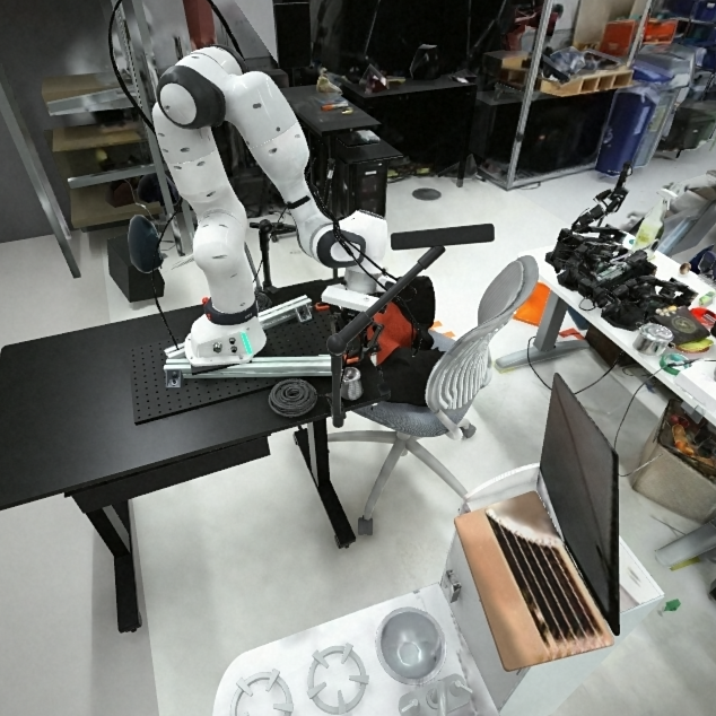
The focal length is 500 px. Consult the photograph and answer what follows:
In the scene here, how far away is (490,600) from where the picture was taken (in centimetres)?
87.0

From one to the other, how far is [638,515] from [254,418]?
1.572 meters

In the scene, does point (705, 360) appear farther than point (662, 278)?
No

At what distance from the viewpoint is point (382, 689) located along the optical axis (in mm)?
1104

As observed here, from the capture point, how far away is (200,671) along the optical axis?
5.044 feet

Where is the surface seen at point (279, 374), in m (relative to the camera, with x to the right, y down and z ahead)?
(-0.213, 0.045, 1.367)

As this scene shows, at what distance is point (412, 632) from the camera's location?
1.237m

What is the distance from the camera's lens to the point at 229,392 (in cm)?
133.3

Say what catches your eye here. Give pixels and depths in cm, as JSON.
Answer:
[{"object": "gray chair", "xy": [470, 373], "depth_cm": 153.3}, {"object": "spray bottle", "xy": [656, 229], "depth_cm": 202.9}, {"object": "laptop", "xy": [533, 604], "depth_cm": 86.4}]

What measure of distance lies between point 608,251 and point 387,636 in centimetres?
170.4

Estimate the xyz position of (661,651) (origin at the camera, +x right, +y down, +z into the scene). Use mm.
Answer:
(958, 927, 1590)

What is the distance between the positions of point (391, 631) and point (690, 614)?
1134 mm

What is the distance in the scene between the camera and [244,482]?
6.707 ft

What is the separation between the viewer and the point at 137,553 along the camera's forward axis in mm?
1816

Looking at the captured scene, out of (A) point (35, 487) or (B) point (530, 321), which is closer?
(A) point (35, 487)

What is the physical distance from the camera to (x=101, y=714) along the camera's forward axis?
145.4 cm

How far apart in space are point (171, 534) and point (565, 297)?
173.6 centimetres

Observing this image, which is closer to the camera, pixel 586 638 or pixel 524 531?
pixel 586 638
